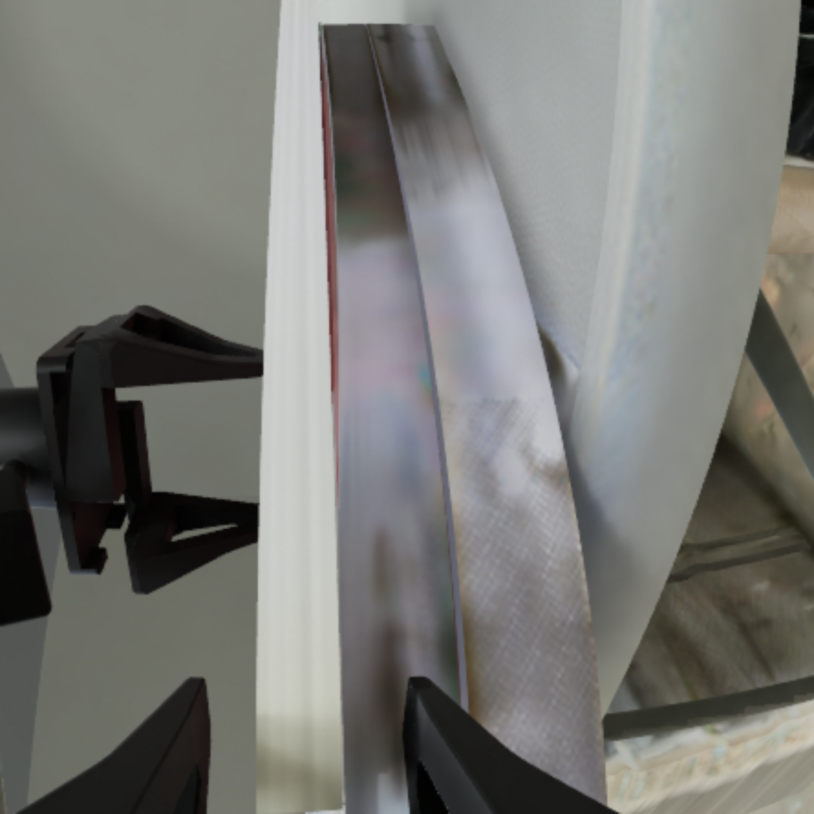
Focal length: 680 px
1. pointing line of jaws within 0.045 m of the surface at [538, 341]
No.
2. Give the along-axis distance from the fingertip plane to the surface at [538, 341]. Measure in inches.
3.6 in.
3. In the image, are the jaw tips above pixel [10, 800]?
Yes.
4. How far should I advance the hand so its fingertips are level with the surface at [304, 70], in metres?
0.107 m.
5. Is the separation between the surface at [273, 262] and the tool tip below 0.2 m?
Yes.
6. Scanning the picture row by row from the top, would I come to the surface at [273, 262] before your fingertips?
Yes.
